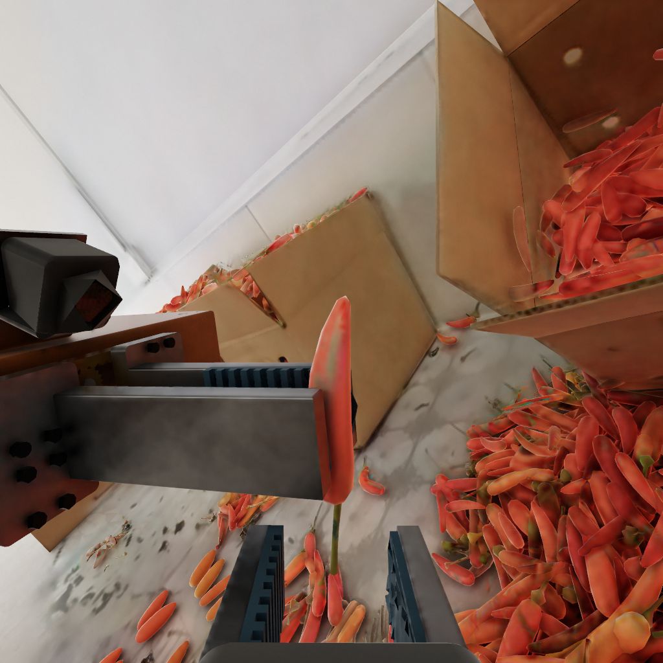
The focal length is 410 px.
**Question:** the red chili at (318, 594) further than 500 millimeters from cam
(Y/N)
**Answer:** N

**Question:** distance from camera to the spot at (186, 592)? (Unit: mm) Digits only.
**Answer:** 483

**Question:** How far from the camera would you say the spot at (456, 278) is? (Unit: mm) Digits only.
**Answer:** 231

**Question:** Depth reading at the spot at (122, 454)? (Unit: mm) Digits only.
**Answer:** 101

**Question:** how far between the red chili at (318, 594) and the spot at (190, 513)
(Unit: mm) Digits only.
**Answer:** 374

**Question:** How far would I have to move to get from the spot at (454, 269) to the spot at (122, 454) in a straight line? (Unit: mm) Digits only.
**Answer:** 192

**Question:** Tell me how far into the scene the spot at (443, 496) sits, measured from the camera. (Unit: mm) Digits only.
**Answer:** 364

